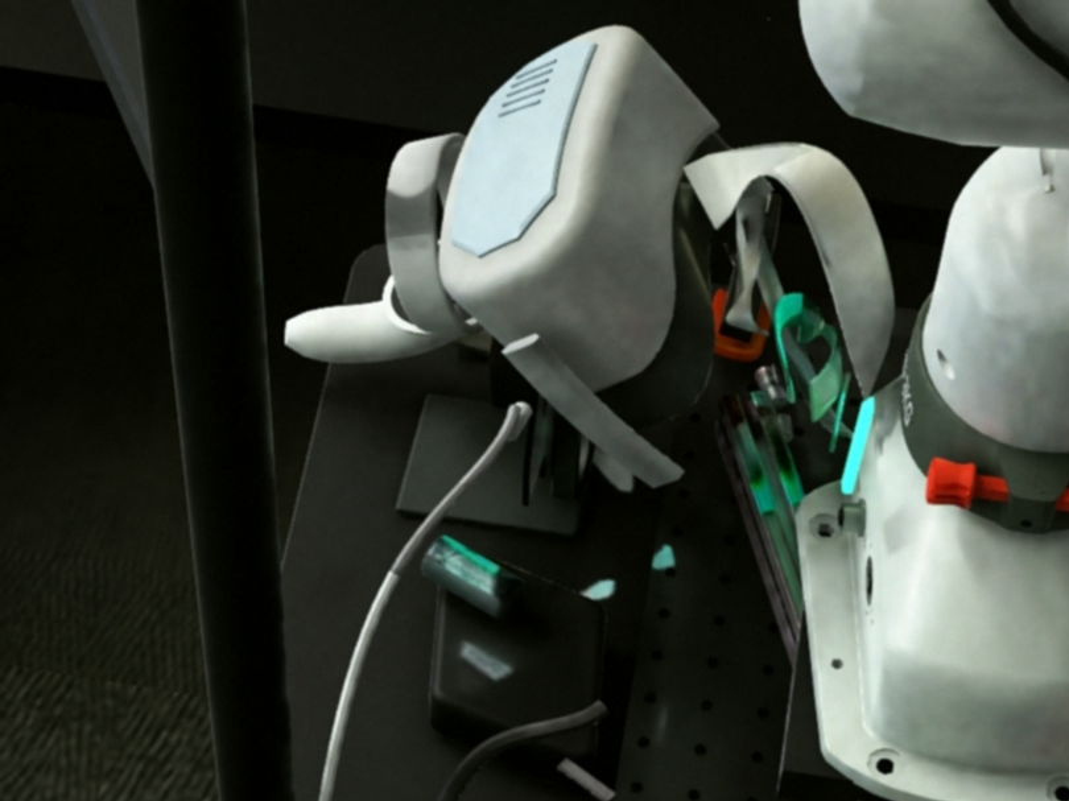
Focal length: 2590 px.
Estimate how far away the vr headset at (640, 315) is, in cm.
116.1
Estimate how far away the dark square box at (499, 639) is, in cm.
121.2
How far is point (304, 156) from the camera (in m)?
2.51
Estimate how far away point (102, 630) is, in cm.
216.2
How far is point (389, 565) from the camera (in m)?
1.27
